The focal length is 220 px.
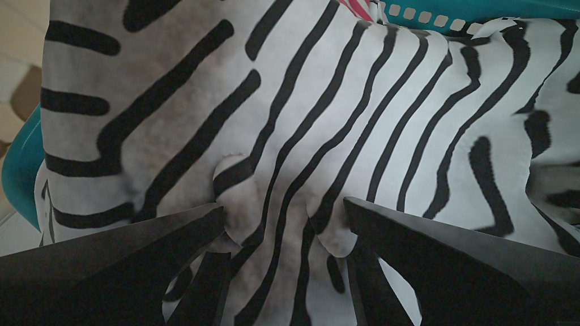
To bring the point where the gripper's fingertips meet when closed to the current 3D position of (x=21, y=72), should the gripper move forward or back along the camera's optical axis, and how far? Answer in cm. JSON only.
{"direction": "forward", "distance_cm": 13.6}

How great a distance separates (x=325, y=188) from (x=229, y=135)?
4.5 centimetres

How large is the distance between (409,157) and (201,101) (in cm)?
11.6

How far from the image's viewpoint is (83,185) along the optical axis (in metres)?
0.067

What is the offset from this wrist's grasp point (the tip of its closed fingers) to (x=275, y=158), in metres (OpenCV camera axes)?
(-0.007, -0.024, 0.000)

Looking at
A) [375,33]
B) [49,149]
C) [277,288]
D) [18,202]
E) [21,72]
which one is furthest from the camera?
[21,72]

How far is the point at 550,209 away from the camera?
0.365 feet

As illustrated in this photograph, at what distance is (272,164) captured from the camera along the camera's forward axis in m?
0.098

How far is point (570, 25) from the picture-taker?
117mm

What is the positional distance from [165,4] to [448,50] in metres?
0.149

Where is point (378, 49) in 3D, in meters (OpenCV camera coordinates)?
(0.044, -0.057, 0.113)

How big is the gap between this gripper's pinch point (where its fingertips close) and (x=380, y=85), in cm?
8.2

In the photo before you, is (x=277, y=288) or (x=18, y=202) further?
(x=18, y=202)

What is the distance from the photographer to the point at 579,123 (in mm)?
110

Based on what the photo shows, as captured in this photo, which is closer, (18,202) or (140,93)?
(140,93)

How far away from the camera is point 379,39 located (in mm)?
116

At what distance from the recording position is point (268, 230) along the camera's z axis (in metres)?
0.093

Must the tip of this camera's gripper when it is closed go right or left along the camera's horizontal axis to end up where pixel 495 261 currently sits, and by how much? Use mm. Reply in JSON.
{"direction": "right", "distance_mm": 28}

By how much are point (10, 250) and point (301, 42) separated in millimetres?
433

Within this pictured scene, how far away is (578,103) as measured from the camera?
4.47 inches

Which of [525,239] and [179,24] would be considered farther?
[525,239]

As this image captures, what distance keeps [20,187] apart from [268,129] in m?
0.198

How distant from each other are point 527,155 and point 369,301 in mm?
121

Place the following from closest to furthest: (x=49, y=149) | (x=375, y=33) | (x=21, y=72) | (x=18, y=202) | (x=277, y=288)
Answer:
(x=49, y=149) < (x=277, y=288) < (x=375, y=33) < (x=18, y=202) < (x=21, y=72)

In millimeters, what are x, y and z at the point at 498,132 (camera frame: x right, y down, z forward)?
(121, -18, 130)

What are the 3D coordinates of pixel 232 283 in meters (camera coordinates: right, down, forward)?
(-0.022, 0.046, 0.085)

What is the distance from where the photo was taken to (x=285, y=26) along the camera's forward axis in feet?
0.303
